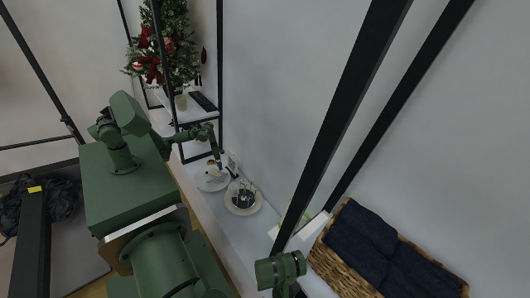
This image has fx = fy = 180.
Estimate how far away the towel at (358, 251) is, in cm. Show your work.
True size ≈ 10.3 cm
Edges: (347, 265), (368, 241)
Size in the image = sqrt((368 - 347)^2 + (265 - 241)^2) = 32 px
Depth = focal length * true size / size in the image = 180 * 10.3 / 32 = 57.9 cm
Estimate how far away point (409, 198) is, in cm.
59.3
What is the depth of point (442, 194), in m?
0.522
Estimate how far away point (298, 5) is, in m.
0.680
